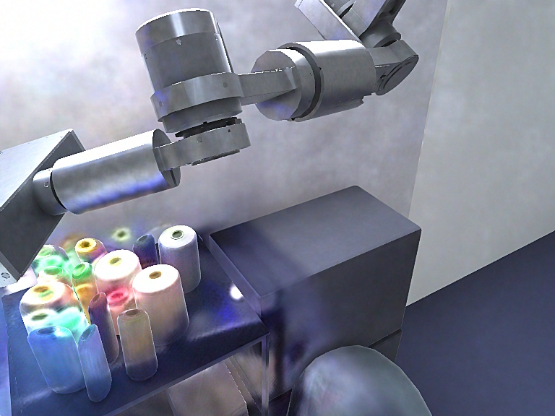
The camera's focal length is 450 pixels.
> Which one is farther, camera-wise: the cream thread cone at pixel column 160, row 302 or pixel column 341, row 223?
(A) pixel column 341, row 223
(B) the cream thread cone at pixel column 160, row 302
A
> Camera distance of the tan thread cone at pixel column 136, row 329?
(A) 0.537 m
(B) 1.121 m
A
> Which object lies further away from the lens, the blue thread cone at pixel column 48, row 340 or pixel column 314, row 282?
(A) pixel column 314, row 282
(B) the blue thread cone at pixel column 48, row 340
A
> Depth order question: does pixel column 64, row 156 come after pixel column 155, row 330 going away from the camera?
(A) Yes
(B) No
B
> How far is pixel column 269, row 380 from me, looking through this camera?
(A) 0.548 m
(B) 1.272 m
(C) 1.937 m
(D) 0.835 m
D
